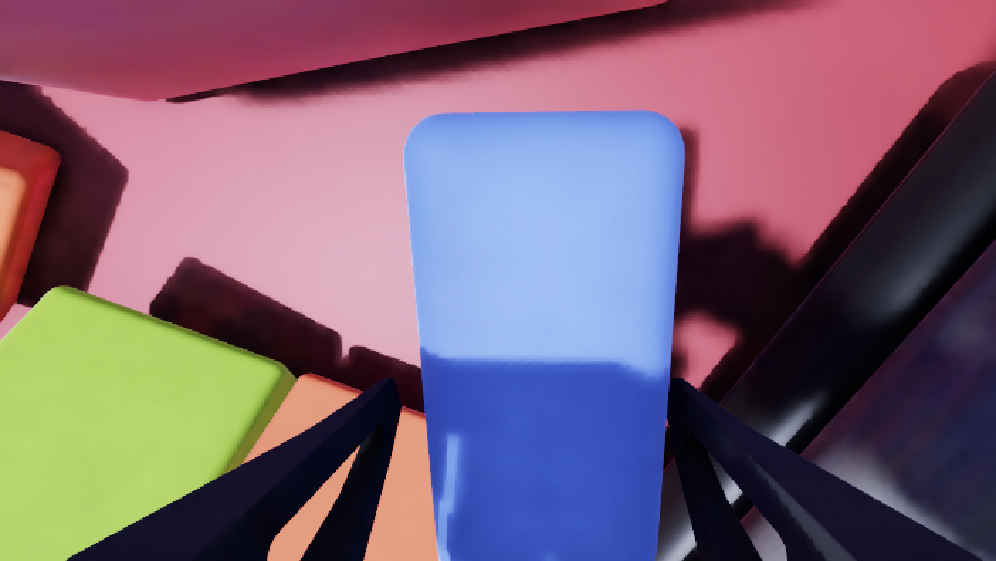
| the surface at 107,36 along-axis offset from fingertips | 12.5 centimetres |
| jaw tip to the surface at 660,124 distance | 8.6 centimetres |
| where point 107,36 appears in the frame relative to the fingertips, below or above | above |
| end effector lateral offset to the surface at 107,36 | left 19.7 centimetres |
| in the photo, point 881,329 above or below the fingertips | above |
